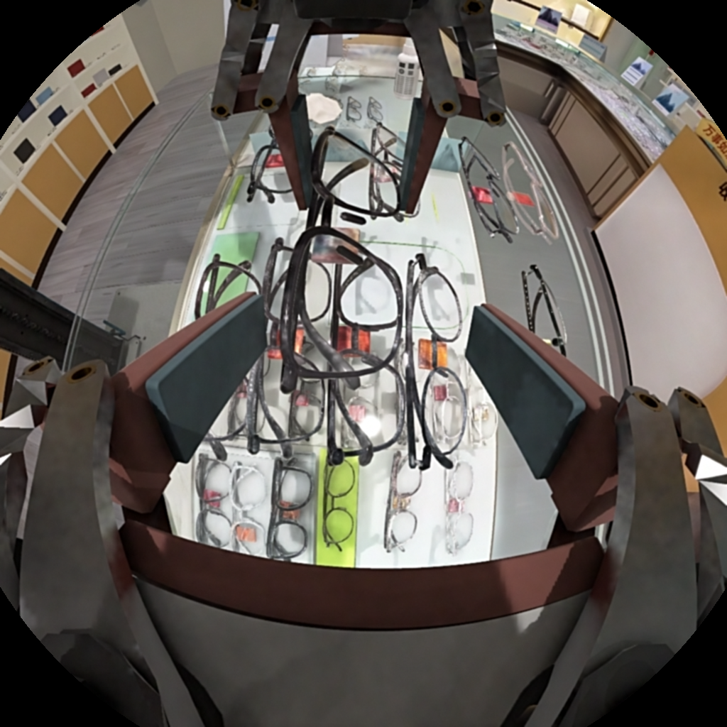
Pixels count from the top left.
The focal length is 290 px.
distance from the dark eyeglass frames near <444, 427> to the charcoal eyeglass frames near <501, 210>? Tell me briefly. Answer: Looks like 195 millimeters.
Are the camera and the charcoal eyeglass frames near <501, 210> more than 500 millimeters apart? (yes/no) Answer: No
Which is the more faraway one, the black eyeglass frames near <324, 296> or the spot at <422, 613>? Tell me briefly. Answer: The black eyeglass frames near <324, 296>, I'd say.
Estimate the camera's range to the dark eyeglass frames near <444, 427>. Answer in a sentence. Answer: It's about 173 millimeters away.
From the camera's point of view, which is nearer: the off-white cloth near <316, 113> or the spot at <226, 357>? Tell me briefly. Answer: The spot at <226, 357>, it seems.
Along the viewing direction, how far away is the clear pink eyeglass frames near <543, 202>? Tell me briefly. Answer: Looks like 222 millimeters.
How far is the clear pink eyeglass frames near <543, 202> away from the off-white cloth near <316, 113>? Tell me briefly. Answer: Around 282 millimeters.
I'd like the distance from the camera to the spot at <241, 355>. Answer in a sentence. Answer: It's about 79 millimeters away.
